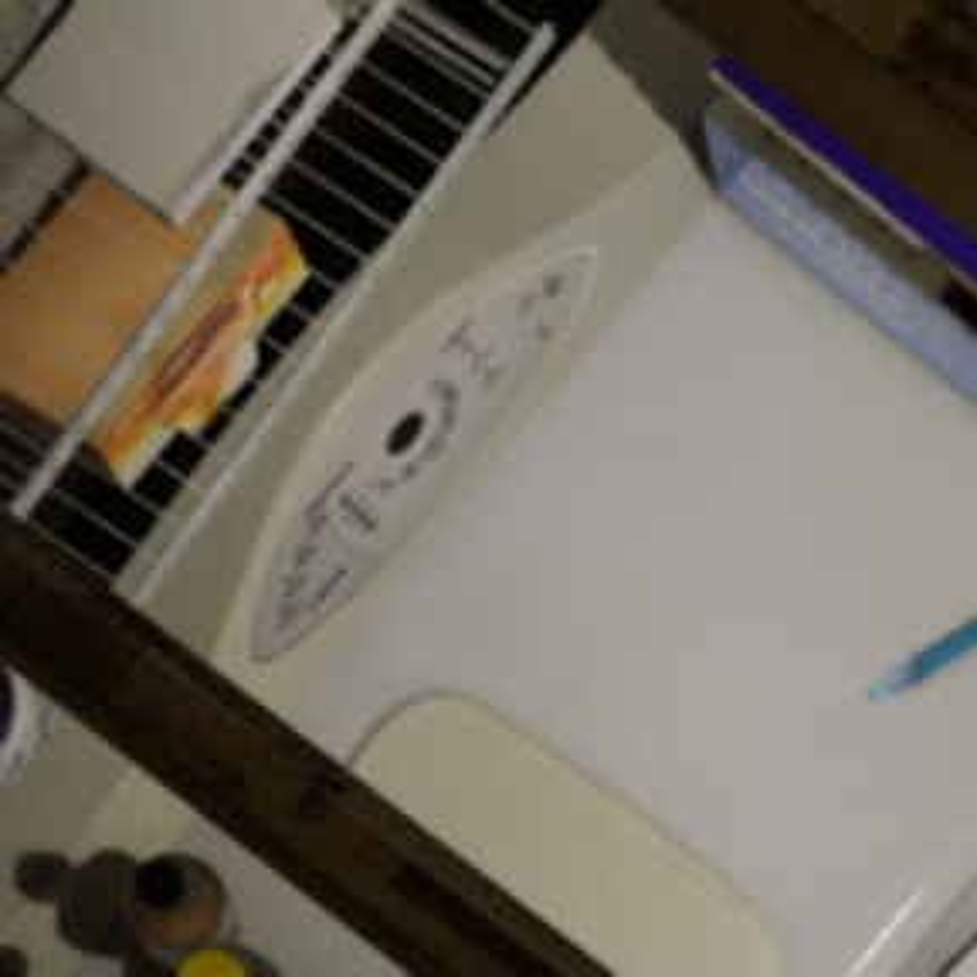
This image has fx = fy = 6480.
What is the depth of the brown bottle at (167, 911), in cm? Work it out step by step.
Actual size ≈ 6.6 cm
Edge pixels: (130, 929), (223, 885)
Size in the image = √((223 - 130)² + (929 - 885)²) = 103 px
Distance = focal length · actual size / size in the image = 6480 · 6.6 / 103 = 415.2 cm
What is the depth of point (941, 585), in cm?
431.2
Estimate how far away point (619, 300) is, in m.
4.345
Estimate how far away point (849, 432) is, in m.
4.333
